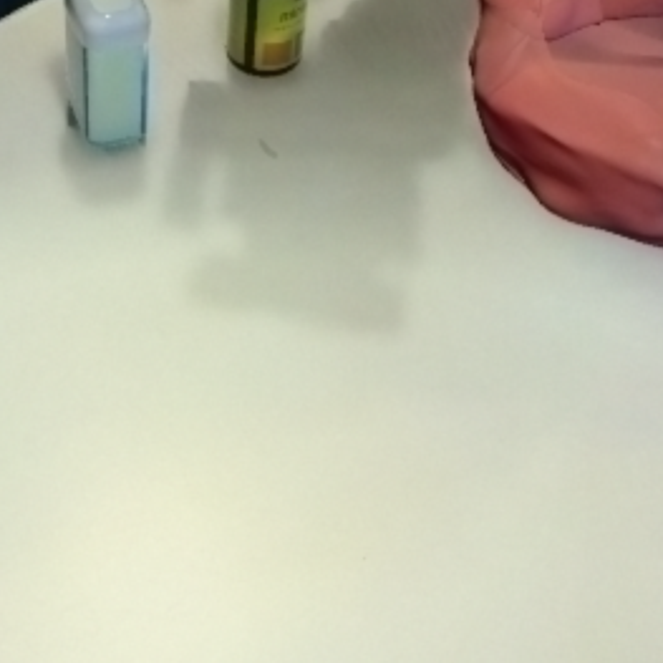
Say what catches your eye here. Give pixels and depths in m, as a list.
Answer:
- salmon-pink bag (591, 132): 0.997 m

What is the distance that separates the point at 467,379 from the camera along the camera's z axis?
3.124 feet

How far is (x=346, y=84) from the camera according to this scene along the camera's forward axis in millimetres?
1107

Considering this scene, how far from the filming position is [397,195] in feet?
3.421

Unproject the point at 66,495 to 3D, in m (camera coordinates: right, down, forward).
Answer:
(-0.131, 0.081, 0.878)

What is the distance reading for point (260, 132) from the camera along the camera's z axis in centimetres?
107.0

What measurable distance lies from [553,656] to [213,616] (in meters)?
0.158

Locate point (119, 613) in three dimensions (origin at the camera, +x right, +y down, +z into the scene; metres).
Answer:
(-0.099, 0.132, 0.836)

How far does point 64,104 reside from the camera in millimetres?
1072

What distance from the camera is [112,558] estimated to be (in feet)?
2.807

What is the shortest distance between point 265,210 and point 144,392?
0.153 m

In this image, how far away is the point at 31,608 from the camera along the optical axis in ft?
2.732

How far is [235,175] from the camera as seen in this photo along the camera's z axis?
1.043 metres

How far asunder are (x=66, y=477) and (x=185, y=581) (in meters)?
0.084

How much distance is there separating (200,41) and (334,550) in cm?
39.4
